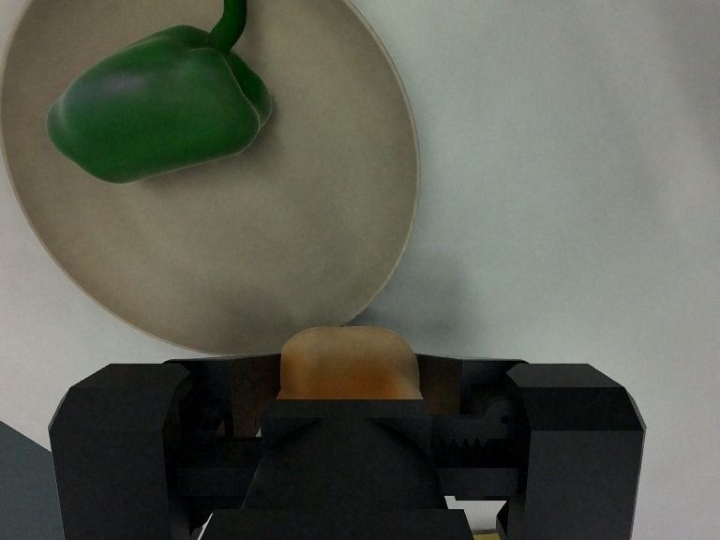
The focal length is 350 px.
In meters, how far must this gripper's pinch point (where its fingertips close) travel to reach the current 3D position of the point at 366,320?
0.06

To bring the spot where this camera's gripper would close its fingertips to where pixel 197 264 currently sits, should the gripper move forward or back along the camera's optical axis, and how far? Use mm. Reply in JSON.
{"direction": "forward", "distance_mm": 30}

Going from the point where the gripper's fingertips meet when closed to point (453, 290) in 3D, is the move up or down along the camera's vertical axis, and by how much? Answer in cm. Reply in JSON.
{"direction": "up", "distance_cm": 3.8}

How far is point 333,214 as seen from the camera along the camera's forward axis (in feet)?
0.73

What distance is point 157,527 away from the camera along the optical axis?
0.11 metres

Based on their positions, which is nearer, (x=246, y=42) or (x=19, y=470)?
(x=246, y=42)

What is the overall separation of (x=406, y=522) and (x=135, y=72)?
0.17 metres

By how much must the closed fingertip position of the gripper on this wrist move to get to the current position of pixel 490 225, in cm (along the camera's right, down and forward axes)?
(9.0, -8.2, 2.6)

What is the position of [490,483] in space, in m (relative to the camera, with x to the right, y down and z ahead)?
(0.042, 0.068, 0.113)

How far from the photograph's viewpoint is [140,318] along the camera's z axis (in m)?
0.23

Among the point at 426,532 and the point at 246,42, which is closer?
the point at 426,532

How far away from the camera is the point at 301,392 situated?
17.8 centimetres

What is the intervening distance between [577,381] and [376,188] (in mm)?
146

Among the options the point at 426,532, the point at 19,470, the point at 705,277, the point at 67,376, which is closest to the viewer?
the point at 426,532

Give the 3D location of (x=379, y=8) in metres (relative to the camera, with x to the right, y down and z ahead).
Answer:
(0.010, -0.140, 0.188)

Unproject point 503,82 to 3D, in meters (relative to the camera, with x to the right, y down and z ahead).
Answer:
(0.082, -0.107, 0.201)

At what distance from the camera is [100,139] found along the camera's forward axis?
0.14 meters

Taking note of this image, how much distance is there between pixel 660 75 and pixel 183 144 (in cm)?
25.7

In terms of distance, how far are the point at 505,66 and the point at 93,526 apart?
27.0 cm

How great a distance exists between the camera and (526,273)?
0.24 m

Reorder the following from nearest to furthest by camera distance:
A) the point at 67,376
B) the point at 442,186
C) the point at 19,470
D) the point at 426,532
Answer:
the point at 426,532
the point at 442,186
the point at 67,376
the point at 19,470

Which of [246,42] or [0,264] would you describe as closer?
[246,42]

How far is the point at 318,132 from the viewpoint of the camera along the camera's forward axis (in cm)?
20.6

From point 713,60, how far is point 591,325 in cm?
17.3

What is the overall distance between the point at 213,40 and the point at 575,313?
278 mm

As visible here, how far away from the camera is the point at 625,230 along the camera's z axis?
0.23 metres

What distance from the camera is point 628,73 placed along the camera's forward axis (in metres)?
0.20
